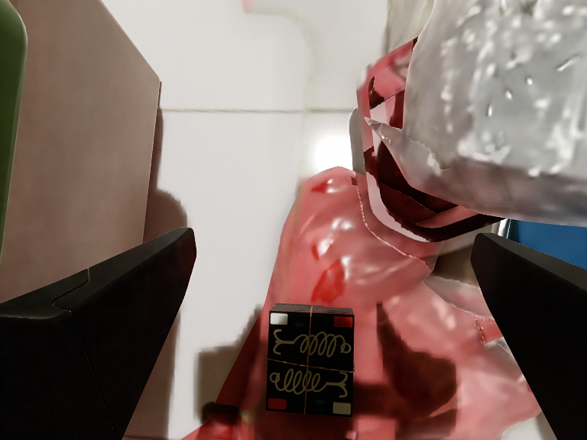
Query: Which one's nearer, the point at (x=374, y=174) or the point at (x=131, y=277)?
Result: the point at (x=131, y=277)
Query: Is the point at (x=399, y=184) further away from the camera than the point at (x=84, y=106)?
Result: yes
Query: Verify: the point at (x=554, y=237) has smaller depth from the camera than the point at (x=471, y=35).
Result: no
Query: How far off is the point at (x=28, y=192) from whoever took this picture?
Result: 18.2 cm
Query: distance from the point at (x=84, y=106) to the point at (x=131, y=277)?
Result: 19.3 cm
